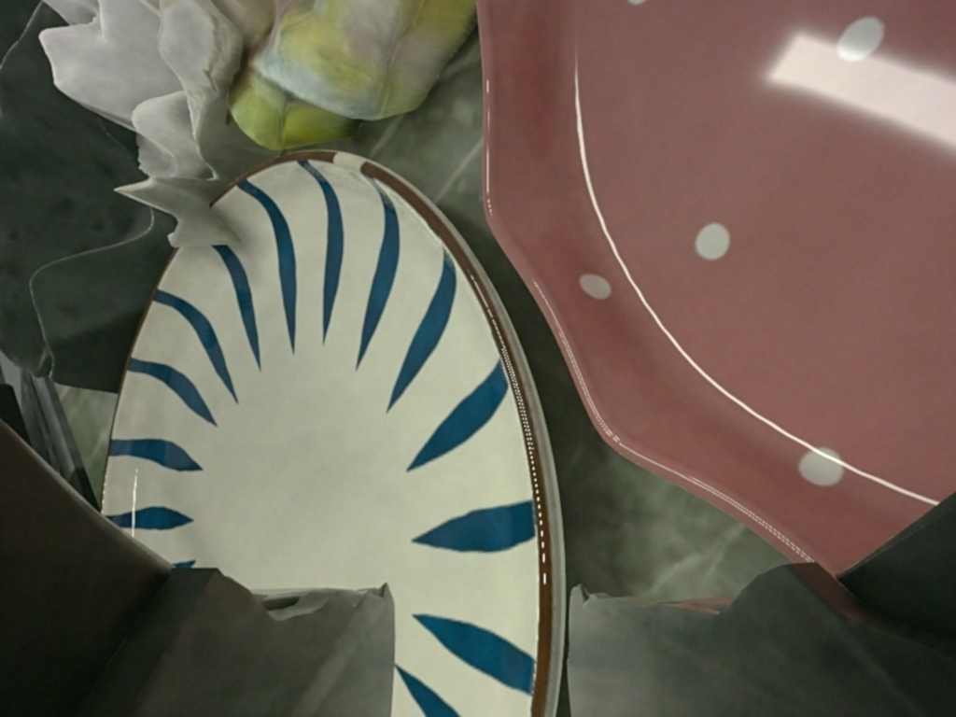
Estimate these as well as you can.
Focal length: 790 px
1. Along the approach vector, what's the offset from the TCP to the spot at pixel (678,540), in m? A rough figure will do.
About 0.03 metres.
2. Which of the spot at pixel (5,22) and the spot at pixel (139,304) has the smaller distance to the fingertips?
The spot at pixel (139,304).
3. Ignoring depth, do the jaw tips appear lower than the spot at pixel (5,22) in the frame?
Yes.
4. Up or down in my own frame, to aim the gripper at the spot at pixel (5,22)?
Up.
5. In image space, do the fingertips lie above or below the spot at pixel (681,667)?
Above.
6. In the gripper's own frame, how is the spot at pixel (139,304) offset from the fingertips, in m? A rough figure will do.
Left 0.11 metres / down 0.03 metres / forward 0.17 metres.
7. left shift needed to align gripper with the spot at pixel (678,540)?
No.
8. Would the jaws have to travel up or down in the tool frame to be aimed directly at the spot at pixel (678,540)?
Down.
